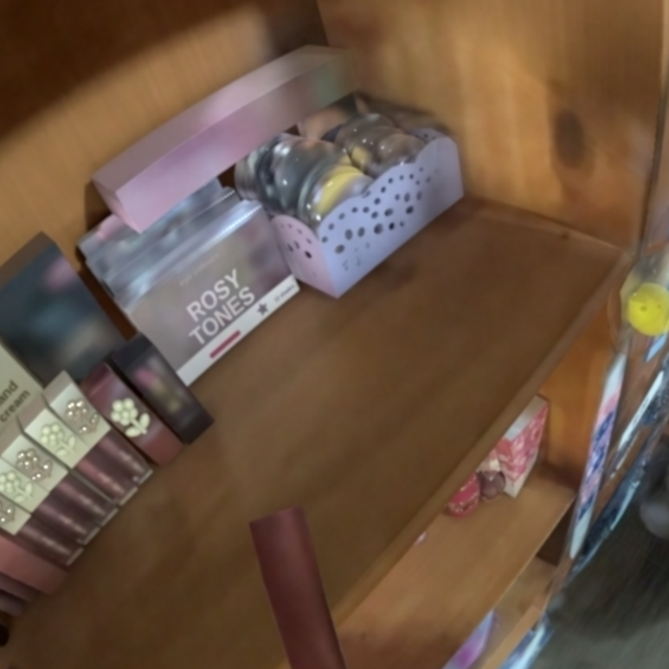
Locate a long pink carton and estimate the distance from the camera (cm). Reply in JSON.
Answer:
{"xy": [191, 166], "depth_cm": 33.1}

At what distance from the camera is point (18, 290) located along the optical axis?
266mm

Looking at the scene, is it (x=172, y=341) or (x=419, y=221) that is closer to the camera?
(x=172, y=341)

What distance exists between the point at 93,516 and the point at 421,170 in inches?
13.67

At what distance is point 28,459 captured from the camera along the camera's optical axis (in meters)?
0.234

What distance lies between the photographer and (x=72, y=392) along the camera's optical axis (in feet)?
0.804

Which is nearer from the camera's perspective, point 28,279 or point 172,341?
point 28,279

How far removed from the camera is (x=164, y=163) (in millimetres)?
315

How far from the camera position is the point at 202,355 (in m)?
0.354

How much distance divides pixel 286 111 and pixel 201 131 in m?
0.074

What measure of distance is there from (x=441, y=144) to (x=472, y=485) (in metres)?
0.382

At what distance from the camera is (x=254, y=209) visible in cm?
34.7

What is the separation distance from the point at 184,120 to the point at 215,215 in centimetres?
7.9

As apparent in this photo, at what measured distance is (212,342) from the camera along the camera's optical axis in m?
0.357

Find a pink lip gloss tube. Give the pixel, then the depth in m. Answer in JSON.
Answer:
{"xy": [285, 554], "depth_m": 0.177}

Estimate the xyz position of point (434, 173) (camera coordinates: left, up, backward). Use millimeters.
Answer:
(-80, 136, -393)

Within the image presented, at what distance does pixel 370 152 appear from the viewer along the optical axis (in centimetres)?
39.2

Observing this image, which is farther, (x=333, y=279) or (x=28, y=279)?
(x=333, y=279)

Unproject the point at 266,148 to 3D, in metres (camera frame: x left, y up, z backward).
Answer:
(0.053, 0.142, -0.359)
